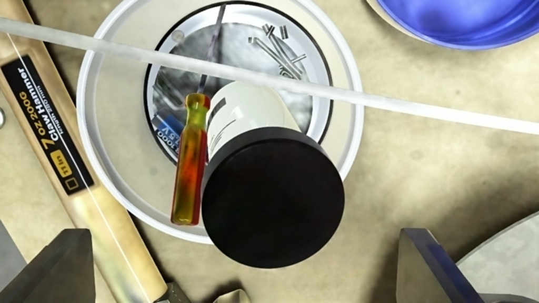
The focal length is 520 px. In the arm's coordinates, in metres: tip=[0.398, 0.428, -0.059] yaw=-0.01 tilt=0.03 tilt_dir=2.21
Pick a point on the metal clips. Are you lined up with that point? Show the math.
Metal clips: at (290, 64)
Where the gripper would land: (255, 203)
Error right in the picture ~ 0.014 m
Error up in the picture ~ 0.039 m
Picture right, in the arm's axes = (cos(yaw), sin(yaw)) = (cos(-0.01), sin(-0.01)) = (1.000, -0.010)
Picture up, in the arm's axes = (-sin(yaw), cos(yaw)) = (0.010, 1.000)
Move = error right * picture right + error up * picture up = 0.014 * (1.000, -0.010) + 0.039 * (0.010, 1.000) = (0.014, 0.039) m
New position = tip + move = (0.398, 0.428) + (0.014, 0.039) = (0.412, 0.467) m
Length of the move = sqrt(0.014**2 + 0.039**2) = 0.041 m
Lined up (within 0.02 m)? 0.041 >= 0.02, so no
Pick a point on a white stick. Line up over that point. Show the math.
White stick: at (131, 52)
Where the gripper would land: (255, 203)
Error right in the picture ~ -0.051 m
Error up in the picture ~ 0.047 m
Picture right, in the arm's axes = (cos(yaw), sin(yaw)) = (cos(-0.01), sin(-0.01)) = (1.000, -0.010)
Picture up, in the arm's axes = (-sin(yaw), cos(yaw)) = (0.010, 1.000)
Move = error right * picture right + error up * picture up = -0.051 * (1.000, -0.010) + 0.047 * (0.010, 1.000) = (-0.051, 0.048) m
New position = tip + move = (0.398, 0.428) + (-0.051, 0.048) = (0.347, 0.476) m
Length of the move = sqrt((-0.051)**2 + 0.048**2) = 0.070 m
Lined up already (within 0.02 m)? 0.070 >= 0.02, so no
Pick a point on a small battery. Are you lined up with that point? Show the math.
Small battery: at (170, 136)
Where the gripper would land: (255, 203)
Error right in the picture ~ -0.048 m
Error up in the picture ~ 0.004 m
Picture right, in the arm's axes = (cos(yaw), sin(yaw)) = (cos(-0.01), sin(-0.01)) = (1.000, -0.010)
Picture up, in the arm's axes = (-sin(yaw), cos(yaw)) = (0.010, 1.000)
Move = error right * picture right + error up * picture up = -0.048 * (1.000, -0.010) + 0.004 * (0.010, 1.000) = (-0.048, 0.004) m
New position = tip + move = (0.398, 0.428) + (-0.048, 0.004) = (0.350, 0.432) m
Length of the move = sqrt((-0.048)**2 + 0.004**2) = 0.048 m
Lined up (within 0.02 m)? 0.048 >= 0.02, so no
